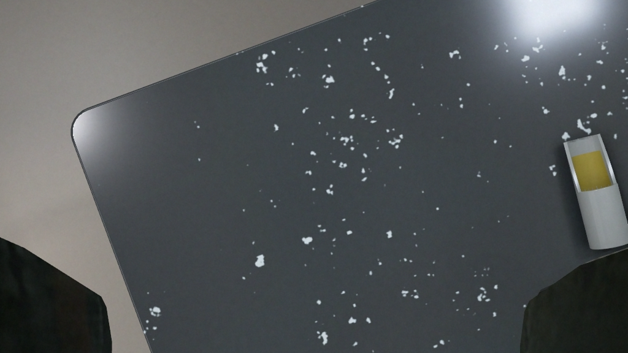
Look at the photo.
* **gripper advance to level with the short hollow cylinder located at (601, 196):** 24.3 cm
* **fingertip-to-spot at pixel (320, 179) distance:** 28.8 cm
* **the short hollow cylinder located at (601, 196) L-R distance from jaws:** 14.8 cm to the right
* **L/R of the spot at pixel (523, 60) w.r.t. gripper:** Right
* **the spot at pixel (100, 135) ahead of fingertips along the gripper's pointing direction:** 27.5 cm
